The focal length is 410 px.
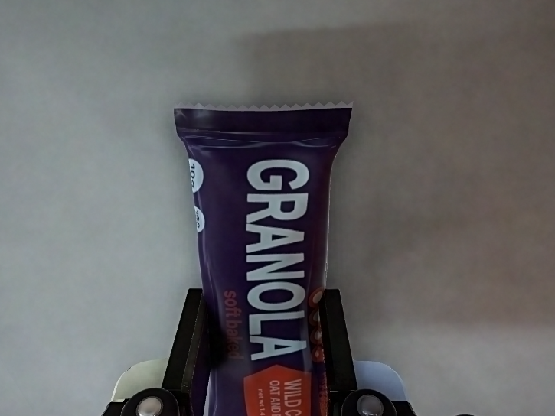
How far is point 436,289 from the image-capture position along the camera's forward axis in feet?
0.501

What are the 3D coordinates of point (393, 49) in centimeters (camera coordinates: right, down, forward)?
(3.7, -5.1, 13.1)

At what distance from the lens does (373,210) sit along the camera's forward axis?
0.145 m

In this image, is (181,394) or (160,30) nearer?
(181,394)

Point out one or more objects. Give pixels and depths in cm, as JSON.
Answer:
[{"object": "purple snack bar", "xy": [233, 160], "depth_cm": 10.9}]

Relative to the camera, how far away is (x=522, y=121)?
137mm

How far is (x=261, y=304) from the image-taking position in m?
0.115

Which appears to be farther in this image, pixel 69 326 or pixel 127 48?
pixel 69 326

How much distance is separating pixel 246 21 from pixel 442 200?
0.292 ft

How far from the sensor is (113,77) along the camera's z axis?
13.2cm

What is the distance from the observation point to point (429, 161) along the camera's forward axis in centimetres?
14.0

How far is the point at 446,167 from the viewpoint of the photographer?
141 millimetres

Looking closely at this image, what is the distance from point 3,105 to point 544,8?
0.575 feet

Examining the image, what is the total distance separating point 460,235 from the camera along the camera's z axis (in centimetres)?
14.7

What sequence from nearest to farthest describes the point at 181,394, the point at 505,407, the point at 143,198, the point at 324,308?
the point at 181,394 < the point at 324,308 < the point at 143,198 < the point at 505,407

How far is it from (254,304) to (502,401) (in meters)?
0.121

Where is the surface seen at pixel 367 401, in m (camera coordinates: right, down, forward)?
(0.019, 0.041, 0.087)

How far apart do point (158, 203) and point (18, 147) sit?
4.9 centimetres
